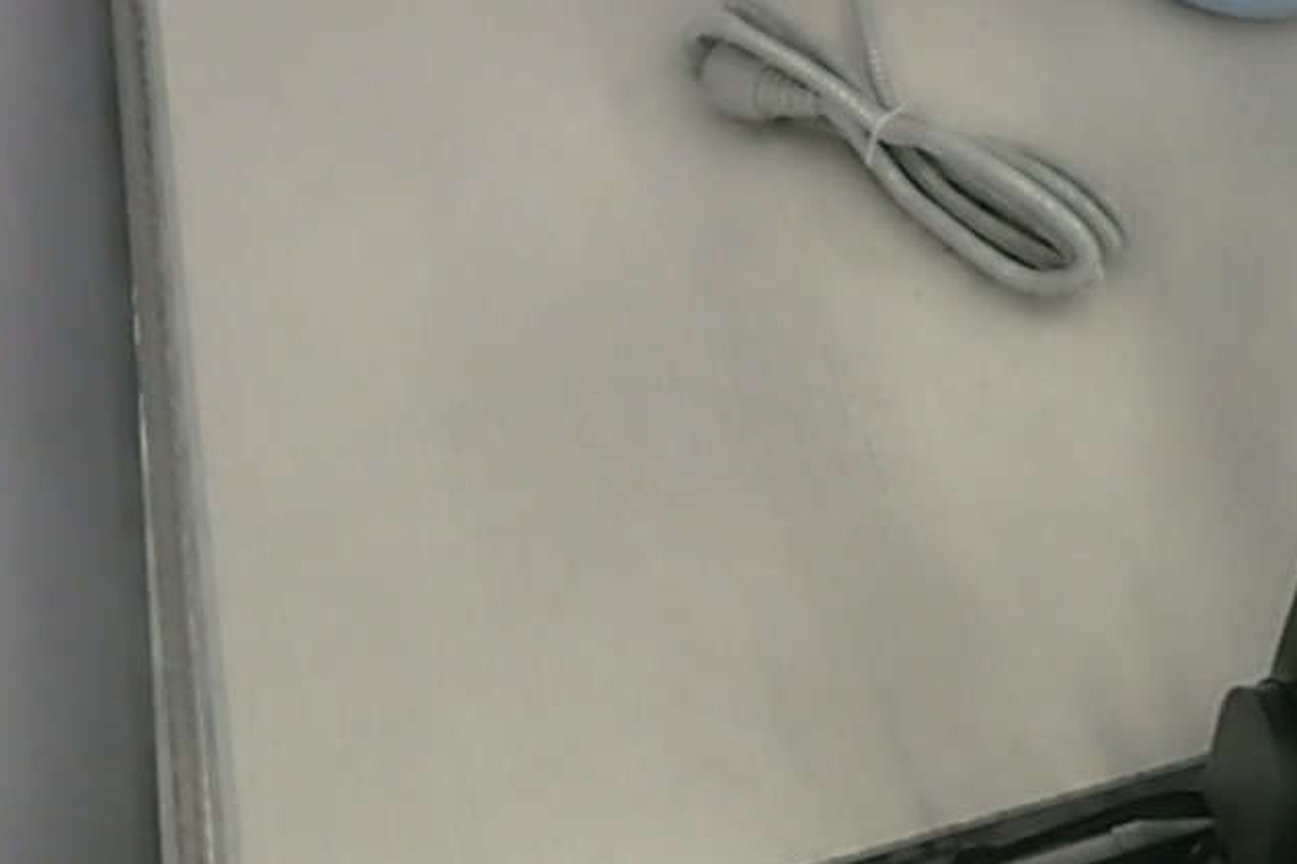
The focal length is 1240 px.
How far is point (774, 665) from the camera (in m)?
0.375
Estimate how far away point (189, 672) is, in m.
0.388
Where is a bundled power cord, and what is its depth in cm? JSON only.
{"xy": [834, 93], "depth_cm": 42.8}
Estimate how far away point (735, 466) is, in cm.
40.5
